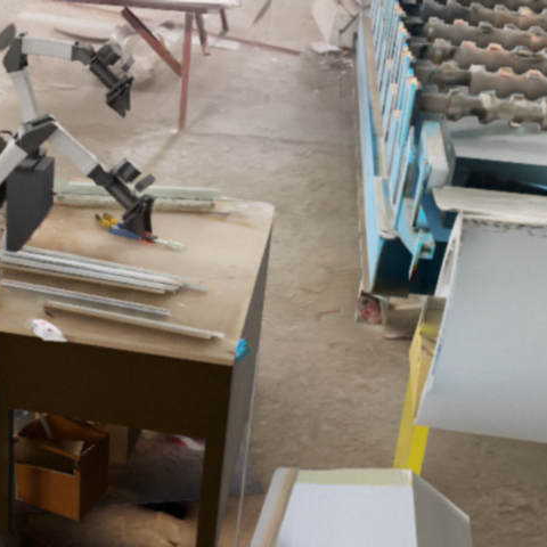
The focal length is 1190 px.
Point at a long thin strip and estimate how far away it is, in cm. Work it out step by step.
Location: (81, 311)
Opposite edges: (41, 304), (212, 338)
Size in pixels = sqrt((212 - 41)^2 + (338 - 304)^2) = 174 px
Actual size ≈ 49.2 cm
Depth = focal length * actual size / size in pixels = 1190 * 49.2 / 174 = 336.5 cm
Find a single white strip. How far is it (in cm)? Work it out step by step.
Location: (123, 303)
Opposite edges: (0, 280), (170, 312)
Size in pixels = sqrt((170 - 0)^2 + (312 - 280)^2) = 173 px
Actual size ≈ 50.8 cm
Depth = focal length * actual size / size in pixels = 1190 * 50.8 / 173 = 349.4 cm
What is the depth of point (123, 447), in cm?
383.4
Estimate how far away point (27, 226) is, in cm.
435.8
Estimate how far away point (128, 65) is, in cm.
405.6
